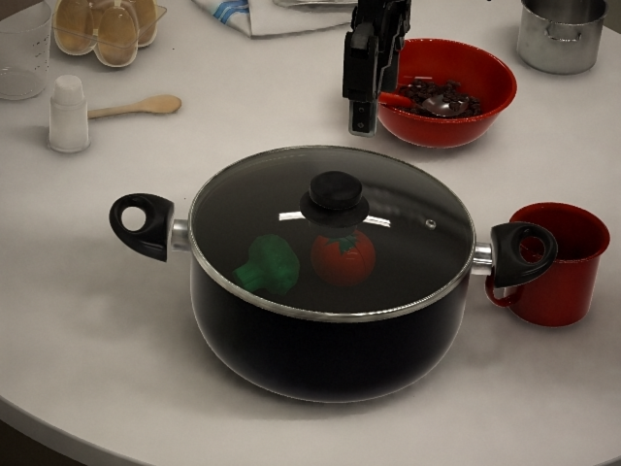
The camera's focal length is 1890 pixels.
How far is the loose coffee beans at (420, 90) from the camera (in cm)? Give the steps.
Actual size ~ 3.2 cm
Endpoints: (410, 88), (439, 95)
Size in the image = sqrt((439 - 410)**2 + (95 - 88)**2) = 30 px
Distance = focal length * actual size / size in the image = 1890 * 3.2 / 30 = 201.6 cm
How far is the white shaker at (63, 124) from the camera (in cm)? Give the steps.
Actual size ~ 3.7 cm
Endpoints: (49, 124), (87, 124)
Size in the image = 87 - 49 = 38 px
Distance = focal length * actual size / size in the image = 1890 * 3.7 / 38 = 184.0 cm
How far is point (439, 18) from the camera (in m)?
2.145
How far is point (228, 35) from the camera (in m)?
2.085
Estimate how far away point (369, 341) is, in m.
1.539
